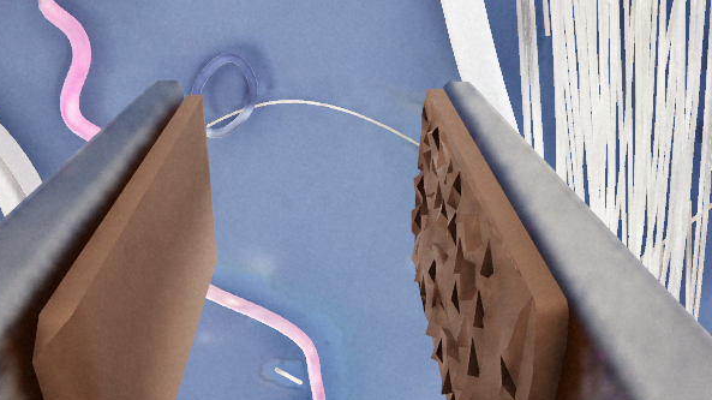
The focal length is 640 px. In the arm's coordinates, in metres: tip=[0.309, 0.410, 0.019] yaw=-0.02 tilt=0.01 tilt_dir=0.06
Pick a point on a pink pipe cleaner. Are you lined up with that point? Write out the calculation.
Pink pipe cleaner: pixel (71, 28)
Where the gripper would land: (315, 51)
Error right in the picture ≈ -0.056 m
Error up in the picture ≈ 0.007 m
Picture right, in the arm's axes = (cos(yaw), sin(yaw)) = (cos(-0.02), sin(-0.02)) = (1.000, -0.020)
Picture up, in the arm's axes = (-sin(yaw), cos(yaw)) = (0.020, 1.000)
Move = error right × picture right + error up × picture up = -0.056 × (1.000, -0.020) + 0.007 × (0.020, 1.000) = (-0.056, 0.008) m
New position = tip + move = (0.309, 0.410) + (-0.056, 0.008) = (0.253, 0.418) m
Length of the move = √((-0.056)² + 0.008²) = 0.057 m
Lined up (within 0.02 m)? 0.057 ≥ 0.02, so no
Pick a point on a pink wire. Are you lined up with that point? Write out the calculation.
Pink wire: pixel (239, 306)
Where the gripper would land: (315, 51)
Error right in the picture ≈ -0.023 m
Error up in the picture ≈ -0.071 m
Picture right, in the arm's axes = (cos(yaw), sin(yaw)) = (cos(-0.02), sin(-0.02)) = (1.000, -0.020)
Picture up, in the arm's axes = (-sin(yaw), cos(yaw)) = (0.020, 1.000)
Move = error right × picture right + error up × picture up = -0.023 × (1.000, -0.020) + (-0.071) × (0.020, 1.000) = (-0.024, -0.071) m
New position = tip + move = (0.309, 0.410) + (-0.024, -0.071) = (0.285, 0.339) m
Length of the move = √((-0.024)² + (-0.071)²) = 0.075 m
Lined up (within 0.02 m)? 0.075 ≥ 0.02, so no
